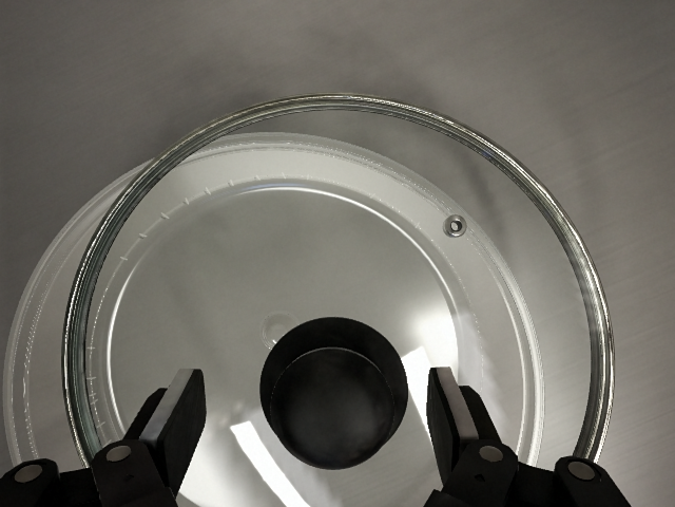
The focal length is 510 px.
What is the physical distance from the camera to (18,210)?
30.0cm

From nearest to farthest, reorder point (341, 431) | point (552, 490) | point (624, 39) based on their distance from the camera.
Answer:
point (552, 490)
point (341, 431)
point (624, 39)

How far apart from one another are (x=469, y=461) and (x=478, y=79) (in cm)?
23.1

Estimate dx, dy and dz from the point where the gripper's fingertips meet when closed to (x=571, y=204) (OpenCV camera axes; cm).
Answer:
(14.1, -7.0, 12.0)

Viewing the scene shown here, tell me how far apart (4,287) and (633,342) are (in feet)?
1.223

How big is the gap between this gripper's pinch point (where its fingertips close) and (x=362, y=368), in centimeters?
1.8

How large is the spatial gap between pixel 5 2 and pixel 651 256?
398 millimetres

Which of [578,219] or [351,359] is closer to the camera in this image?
[351,359]

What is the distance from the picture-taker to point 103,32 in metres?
0.291

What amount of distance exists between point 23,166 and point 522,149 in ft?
0.950

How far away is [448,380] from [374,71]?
7.80 inches

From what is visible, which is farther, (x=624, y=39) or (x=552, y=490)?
(x=624, y=39)

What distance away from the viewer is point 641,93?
0.944ft

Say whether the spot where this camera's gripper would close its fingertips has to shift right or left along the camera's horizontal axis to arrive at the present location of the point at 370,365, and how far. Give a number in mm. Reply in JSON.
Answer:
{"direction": "right", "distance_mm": 19}

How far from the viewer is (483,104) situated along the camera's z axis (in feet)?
0.951

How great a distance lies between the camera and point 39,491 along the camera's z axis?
109mm

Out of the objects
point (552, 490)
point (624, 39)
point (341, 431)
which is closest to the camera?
point (552, 490)

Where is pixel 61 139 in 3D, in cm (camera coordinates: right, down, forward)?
(-16.0, -6.6, 29.6)

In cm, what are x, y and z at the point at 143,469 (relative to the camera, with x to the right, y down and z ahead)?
(-4.4, 4.9, 11.5)

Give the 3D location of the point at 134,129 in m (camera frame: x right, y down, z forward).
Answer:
(-0.118, -0.072, 0.295)

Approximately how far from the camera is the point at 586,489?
10.8 centimetres

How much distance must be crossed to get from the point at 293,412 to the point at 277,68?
0.646ft

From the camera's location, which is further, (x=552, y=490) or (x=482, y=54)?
(x=482, y=54)

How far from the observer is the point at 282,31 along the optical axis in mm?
289

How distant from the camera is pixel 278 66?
29.1cm

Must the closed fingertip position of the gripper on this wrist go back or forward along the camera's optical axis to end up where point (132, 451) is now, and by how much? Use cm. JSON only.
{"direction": "back", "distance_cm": 5.3}

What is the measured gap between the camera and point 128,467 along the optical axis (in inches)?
4.55
